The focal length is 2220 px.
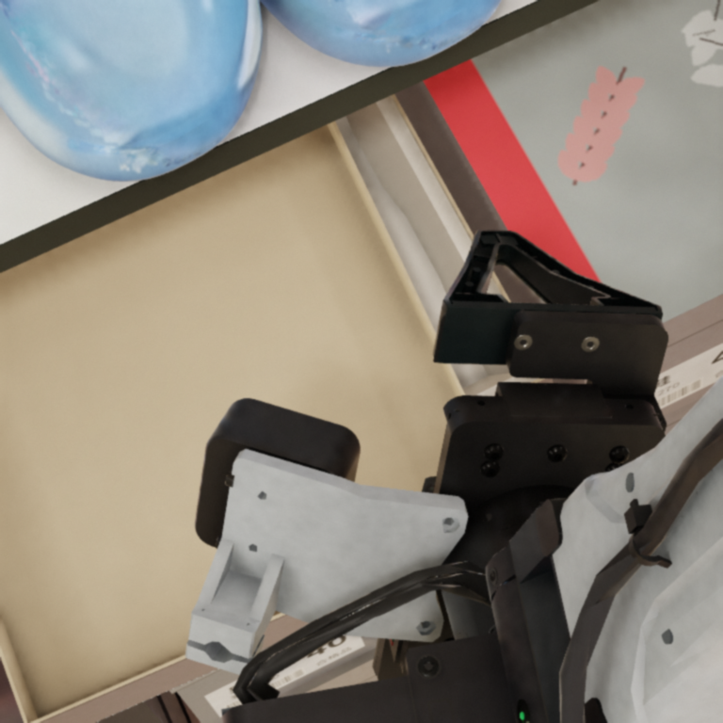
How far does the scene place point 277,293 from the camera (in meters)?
0.997

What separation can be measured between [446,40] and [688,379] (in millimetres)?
333

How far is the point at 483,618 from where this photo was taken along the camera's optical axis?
62.4 cm

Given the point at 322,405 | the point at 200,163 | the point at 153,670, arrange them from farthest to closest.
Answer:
the point at 322,405
the point at 153,670
the point at 200,163

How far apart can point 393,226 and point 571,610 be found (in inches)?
21.35

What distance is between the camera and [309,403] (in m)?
0.974

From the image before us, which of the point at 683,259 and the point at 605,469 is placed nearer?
the point at 605,469

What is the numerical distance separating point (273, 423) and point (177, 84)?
0.144m

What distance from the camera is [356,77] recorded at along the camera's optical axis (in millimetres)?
797

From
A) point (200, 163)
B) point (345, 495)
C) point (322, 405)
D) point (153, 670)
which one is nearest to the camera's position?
point (345, 495)

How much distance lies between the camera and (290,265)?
3.284 ft

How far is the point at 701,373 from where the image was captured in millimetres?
1050

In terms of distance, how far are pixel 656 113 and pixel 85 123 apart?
1.130 ft

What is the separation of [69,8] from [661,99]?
348 millimetres

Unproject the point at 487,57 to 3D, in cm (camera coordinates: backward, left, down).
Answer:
(-102.9, -5.8, -14.0)

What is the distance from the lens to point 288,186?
1.017 meters

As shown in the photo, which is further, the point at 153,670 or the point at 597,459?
the point at 153,670

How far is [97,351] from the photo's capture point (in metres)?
0.996

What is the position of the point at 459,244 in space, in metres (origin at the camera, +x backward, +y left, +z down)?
(-1.002, -0.044, -0.053)

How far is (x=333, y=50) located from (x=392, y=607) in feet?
0.805

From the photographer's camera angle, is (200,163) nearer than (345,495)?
No

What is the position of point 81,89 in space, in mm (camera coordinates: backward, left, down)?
(-747, 94, -91)

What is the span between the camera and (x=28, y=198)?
79.4cm
